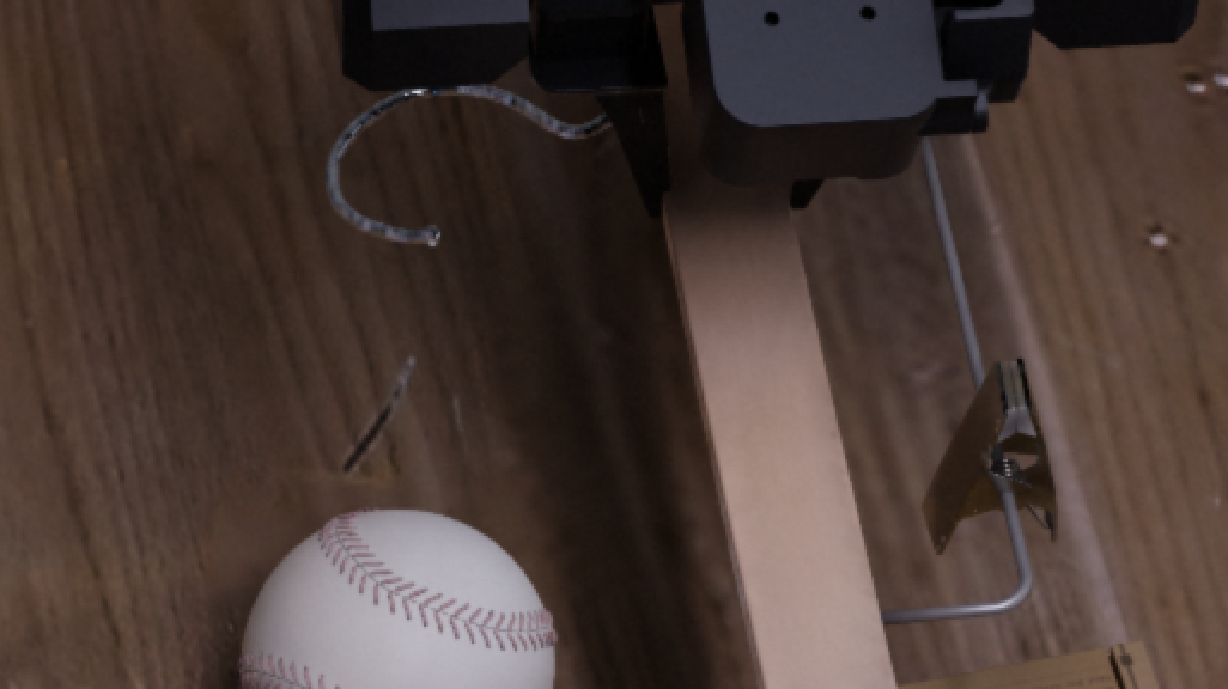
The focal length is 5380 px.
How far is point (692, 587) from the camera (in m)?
1.310
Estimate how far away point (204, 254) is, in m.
1.372
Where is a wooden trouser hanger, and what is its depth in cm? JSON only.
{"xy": [800, 465], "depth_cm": 116.2}
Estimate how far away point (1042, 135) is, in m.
1.393
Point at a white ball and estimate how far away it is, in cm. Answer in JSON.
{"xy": [415, 606], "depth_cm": 122.0}
